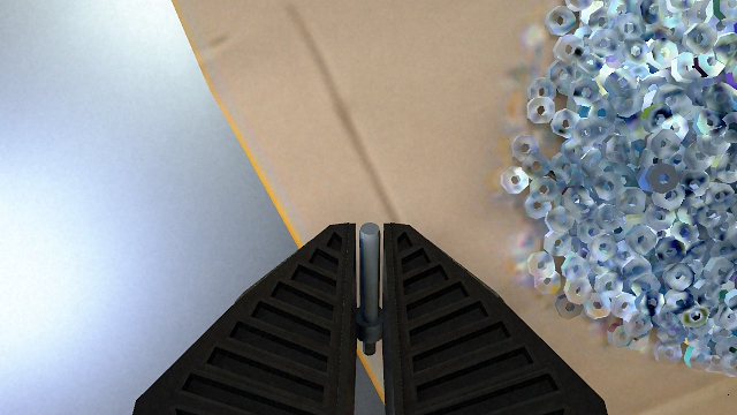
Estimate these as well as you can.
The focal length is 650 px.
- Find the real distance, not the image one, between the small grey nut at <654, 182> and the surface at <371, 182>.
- about 63 millimeters
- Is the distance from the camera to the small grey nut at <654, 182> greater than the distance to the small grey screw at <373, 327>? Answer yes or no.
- yes
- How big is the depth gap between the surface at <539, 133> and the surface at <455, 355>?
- about 68 millimeters
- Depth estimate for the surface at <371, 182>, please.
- about 157 millimeters
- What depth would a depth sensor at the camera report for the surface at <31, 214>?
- about 167 millimeters
